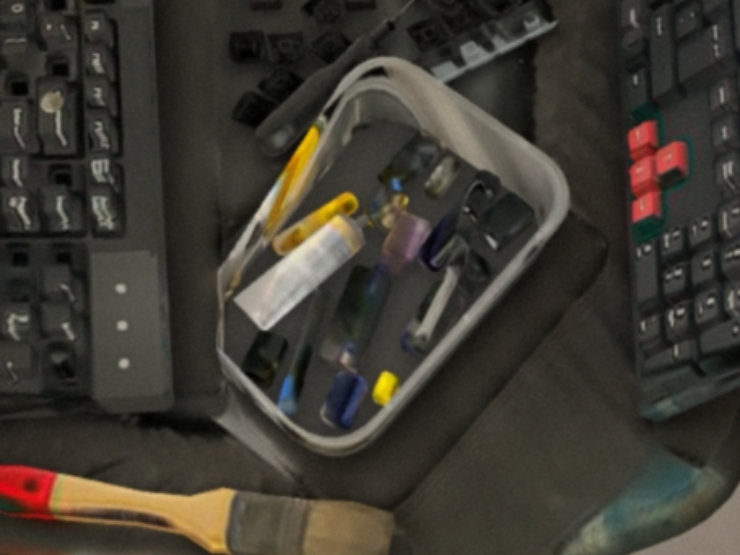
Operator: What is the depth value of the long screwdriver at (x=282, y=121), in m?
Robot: The camera is 0.991 m from the long screwdriver at (x=282, y=121).
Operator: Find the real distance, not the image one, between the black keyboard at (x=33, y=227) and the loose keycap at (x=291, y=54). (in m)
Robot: I'd say 0.156 m.
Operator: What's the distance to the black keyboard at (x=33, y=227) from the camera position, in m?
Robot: Roughly 0.968 m from the viewpoint.
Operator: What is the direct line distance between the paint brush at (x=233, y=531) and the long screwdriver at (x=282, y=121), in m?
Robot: My estimate is 0.205 m.
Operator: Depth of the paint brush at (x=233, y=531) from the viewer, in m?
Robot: I'd say 0.898 m.
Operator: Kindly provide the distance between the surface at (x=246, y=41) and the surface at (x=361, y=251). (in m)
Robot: The distance is about 0.131 m.
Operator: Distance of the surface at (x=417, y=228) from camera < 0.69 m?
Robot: No.
